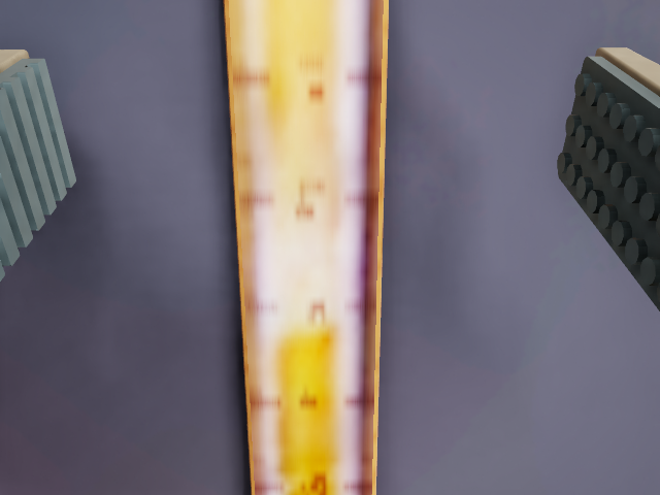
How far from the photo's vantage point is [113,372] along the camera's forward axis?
0.147 meters

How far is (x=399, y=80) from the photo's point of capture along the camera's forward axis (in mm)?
126

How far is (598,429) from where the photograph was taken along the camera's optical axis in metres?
0.155

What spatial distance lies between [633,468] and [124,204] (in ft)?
0.486

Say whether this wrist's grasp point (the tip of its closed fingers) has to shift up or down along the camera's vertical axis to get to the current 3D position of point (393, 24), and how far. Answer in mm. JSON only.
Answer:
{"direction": "up", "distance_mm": 21}

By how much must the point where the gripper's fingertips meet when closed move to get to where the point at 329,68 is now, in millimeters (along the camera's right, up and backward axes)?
(2, 10, -21)

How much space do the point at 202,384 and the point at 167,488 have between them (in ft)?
0.111

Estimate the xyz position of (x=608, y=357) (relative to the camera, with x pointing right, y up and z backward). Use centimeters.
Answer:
(7.0, -2.8, -14.8)

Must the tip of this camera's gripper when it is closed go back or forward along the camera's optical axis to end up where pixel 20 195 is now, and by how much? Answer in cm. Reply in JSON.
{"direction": "back", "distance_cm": 2.2}

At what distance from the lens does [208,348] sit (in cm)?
14.6

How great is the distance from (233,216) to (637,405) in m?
0.114

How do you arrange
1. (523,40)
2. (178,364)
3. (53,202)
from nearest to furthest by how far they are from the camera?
(53,202) < (523,40) < (178,364)

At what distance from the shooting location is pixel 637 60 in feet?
0.258

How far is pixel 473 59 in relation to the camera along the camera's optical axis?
0.411 ft

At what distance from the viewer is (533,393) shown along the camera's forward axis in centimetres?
15.1

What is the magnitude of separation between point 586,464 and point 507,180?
0.083 m

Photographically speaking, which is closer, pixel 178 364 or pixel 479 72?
pixel 479 72

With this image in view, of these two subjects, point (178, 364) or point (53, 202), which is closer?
point (53, 202)

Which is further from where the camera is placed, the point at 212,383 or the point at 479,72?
the point at 212,383

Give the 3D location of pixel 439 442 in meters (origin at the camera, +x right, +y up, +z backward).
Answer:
(0.029, -0.051, -0.156)

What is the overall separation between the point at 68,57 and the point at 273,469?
0.108 m

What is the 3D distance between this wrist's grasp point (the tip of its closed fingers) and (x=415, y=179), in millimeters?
42

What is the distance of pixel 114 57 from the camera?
124 millimetres

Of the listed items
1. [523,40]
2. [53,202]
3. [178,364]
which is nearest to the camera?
[53,202]

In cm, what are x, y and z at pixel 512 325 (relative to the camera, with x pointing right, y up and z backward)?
(4.5, -1.9, -14.5)

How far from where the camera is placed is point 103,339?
14.4 centimetres
